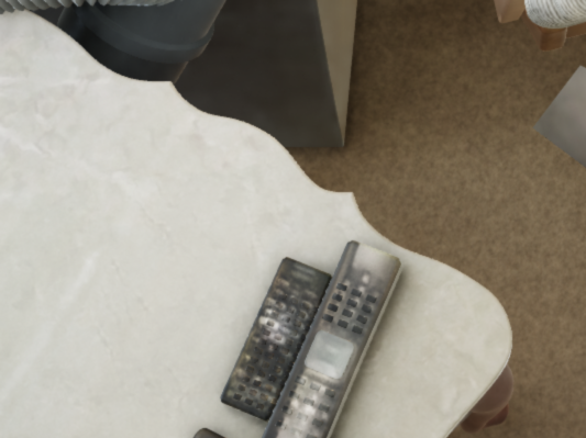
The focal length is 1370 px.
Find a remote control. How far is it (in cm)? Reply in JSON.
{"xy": [356, 274], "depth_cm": 110.2}
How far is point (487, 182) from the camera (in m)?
1.727
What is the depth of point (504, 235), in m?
1.709
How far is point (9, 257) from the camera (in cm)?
116.0
